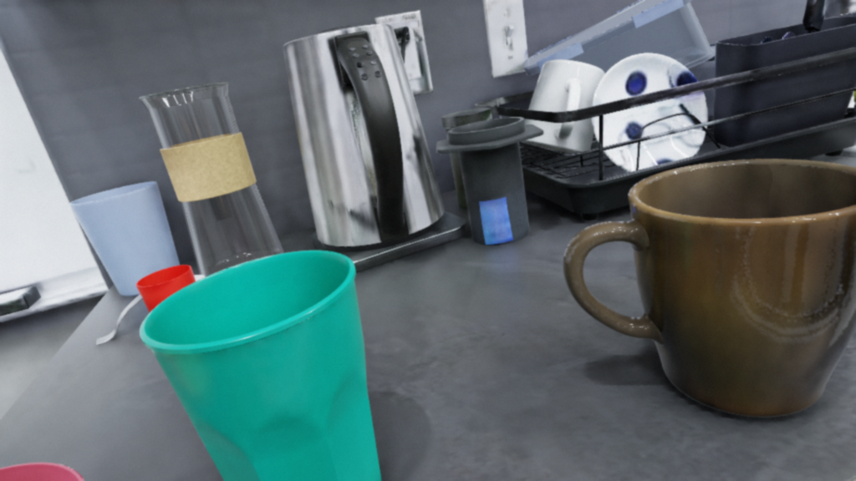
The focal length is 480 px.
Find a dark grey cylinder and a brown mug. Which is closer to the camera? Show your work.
Dark grey cylinder: pixel (484, 198), depth ≈ 48.9 cm
Brown mug: pixel (733, 311), depth ≈ 19.9 cm
Comparison: 19.9 < 48.9
Answer: brown mug
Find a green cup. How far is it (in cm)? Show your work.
Position in the image: (245, 382)
Opposite edges: (171, 386), (365, 362)
Apparent size = √((365 - 171)² + (386 - 362)²) = 195 px
Real size ≈ 7.4 cm
Depth = focal length × real size / apparent size = 480 × 7.4 / 195 = 18.2 cm
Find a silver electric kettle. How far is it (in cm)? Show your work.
Position in the image: (374, 186)
Opposite edges: (332, 28), (386, 247)
Apparent size = √((386 - 332)² + (247 - 28)²) = 226 px
Real size ≈ 22.1 cm
Depth = focal length × real size / apparent size = 480 × 22.1 / 226 = 46.9 cm
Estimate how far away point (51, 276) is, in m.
0.750
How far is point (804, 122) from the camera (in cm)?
53.2
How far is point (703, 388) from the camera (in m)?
0.232
